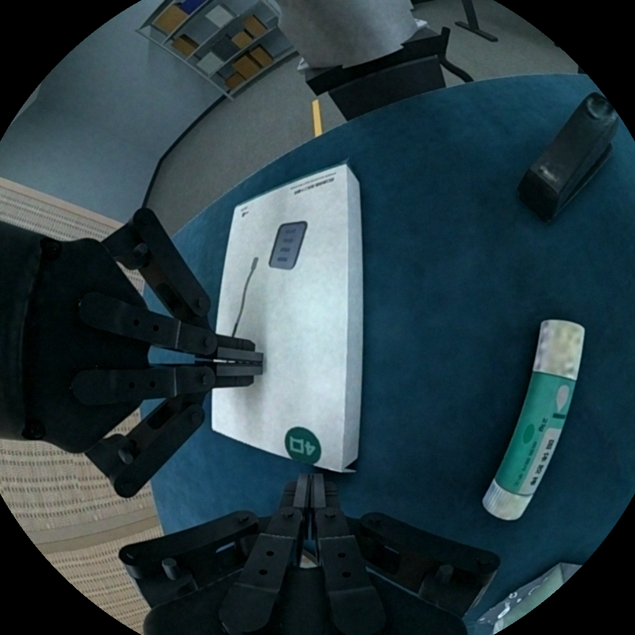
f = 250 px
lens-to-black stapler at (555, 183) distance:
7.1cm
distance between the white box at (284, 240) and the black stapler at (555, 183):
16.6cm
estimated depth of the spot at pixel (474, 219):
11.9cm
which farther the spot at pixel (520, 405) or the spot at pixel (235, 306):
the spot at pixel (235, 306)
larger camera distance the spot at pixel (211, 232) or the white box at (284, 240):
the spot at pixel (211, 232)
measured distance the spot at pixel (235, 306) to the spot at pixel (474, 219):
16.7cm
